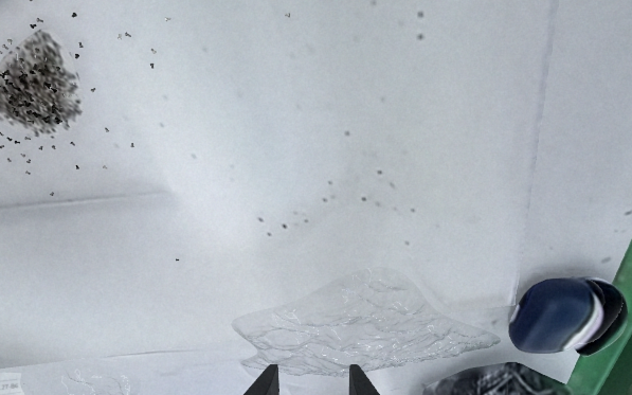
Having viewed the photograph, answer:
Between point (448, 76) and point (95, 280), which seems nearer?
point (448, 76)

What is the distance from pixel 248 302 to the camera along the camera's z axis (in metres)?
0.204

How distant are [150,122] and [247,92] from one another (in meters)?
0.040

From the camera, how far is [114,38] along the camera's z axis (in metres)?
0.124

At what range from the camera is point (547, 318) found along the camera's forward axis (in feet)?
0.673

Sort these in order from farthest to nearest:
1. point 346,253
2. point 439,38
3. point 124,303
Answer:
point 124,303 > point 346,253 > point 439,38

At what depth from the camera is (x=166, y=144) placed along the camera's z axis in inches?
5.77

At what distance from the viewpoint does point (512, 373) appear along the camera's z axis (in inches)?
9.40

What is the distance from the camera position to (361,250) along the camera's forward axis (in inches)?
7.00

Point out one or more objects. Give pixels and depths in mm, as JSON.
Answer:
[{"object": "small case", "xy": [578, 304], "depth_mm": 199}, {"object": "empty clear bag", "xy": [300, 333], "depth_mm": 196}]

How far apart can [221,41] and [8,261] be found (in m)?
0.167

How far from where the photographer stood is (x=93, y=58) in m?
0.128

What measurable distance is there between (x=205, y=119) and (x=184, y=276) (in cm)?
9.4

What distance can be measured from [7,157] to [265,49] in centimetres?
11.9

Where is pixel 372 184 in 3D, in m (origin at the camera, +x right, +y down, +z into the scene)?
(0.025, -0.005, 0.155)

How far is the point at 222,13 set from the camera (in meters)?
0.119

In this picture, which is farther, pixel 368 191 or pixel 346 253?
pixel 346 253

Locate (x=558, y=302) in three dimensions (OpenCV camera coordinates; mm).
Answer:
(140, 61, 199)
